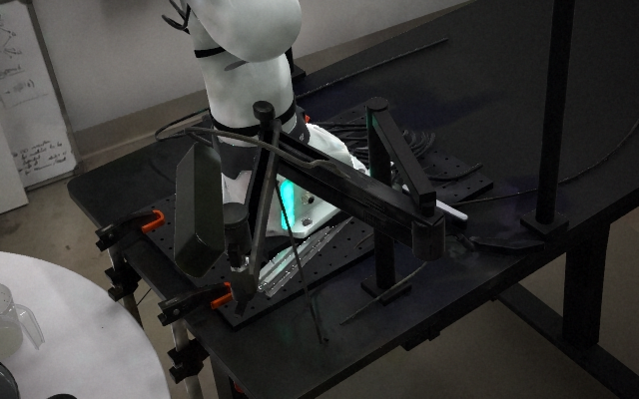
Work out how far point (143, 79) is from the camera's viewpoint. (in feet) Answer in a sentence. It's about 9.6 feet away.
Depth to point (1, 104), please. (in feet) Tell me briefly. 8.8 feet, roughly.
I want to know how far point (586, 143) is from the camera. (in feet) Tell me briefly. Close to 4.7 feet.
Tell me how far into the scene point (43, 360) sits, measured from the camera. (in feet) Answer in a sentence. That's 4.3 feet.
Is point (497, 26) in excess of 10 feet from the lens? No.
Point (586, 143) and point (609, 177): distance? (in feet) Tell me briefly. Estimated: 0.3 feet.
Depth reading at point (609, 177)? (in feet) Answer in a sentence. It's about 4.5 feet away.
